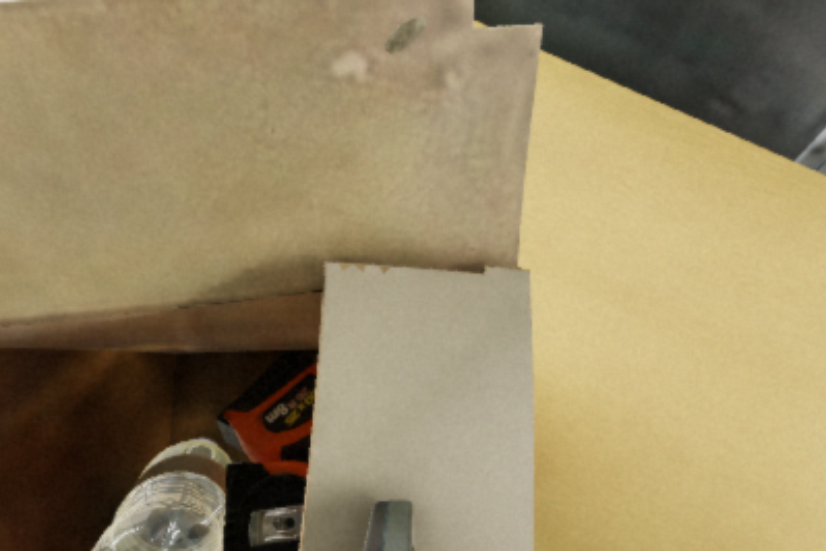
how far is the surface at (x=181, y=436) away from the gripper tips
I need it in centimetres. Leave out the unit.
30.2
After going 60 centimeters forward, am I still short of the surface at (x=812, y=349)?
no
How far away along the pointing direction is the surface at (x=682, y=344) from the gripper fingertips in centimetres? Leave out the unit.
26.7
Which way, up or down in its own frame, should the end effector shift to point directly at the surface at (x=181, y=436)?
down
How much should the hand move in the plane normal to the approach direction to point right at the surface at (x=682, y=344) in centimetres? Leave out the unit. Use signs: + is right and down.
(24.1, -2.8)
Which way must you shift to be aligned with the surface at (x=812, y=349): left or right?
right
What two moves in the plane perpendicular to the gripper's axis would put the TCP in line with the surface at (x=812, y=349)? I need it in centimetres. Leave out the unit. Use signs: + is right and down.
(35.7, -2.4)
